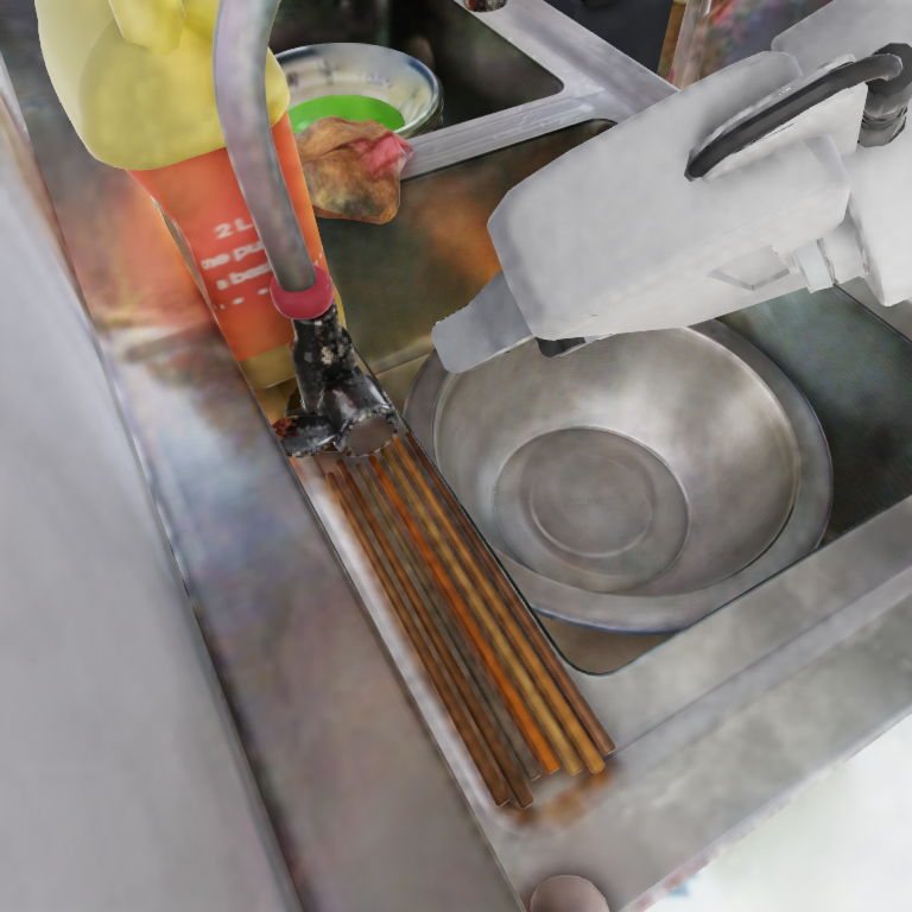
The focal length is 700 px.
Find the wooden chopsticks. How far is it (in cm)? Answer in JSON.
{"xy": [580, 702], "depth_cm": 30.4}
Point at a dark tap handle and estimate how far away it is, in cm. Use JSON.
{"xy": [350, 407], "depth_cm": 34.8}
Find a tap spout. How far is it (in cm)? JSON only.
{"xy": [232, 69], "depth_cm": 24.0}
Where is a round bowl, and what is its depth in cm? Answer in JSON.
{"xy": [415, 96], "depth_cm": 82.5}
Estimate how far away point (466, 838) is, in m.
0.19
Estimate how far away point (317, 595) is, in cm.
23.8
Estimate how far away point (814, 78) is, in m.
0.13
